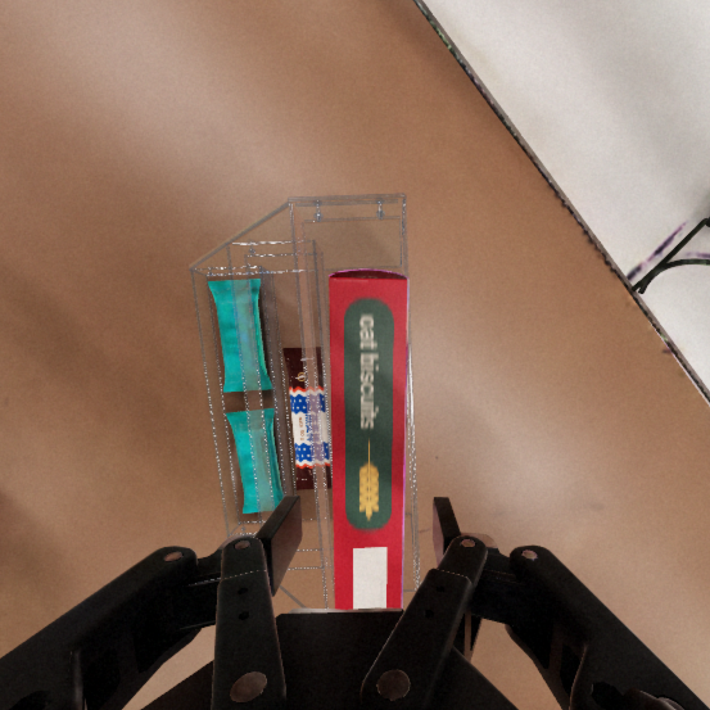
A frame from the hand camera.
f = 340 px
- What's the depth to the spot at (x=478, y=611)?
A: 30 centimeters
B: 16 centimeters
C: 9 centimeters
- C
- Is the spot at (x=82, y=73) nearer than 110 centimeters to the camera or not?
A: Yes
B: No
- A
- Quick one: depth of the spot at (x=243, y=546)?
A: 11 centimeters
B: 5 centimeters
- A
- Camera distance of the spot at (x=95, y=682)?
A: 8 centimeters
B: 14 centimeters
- A
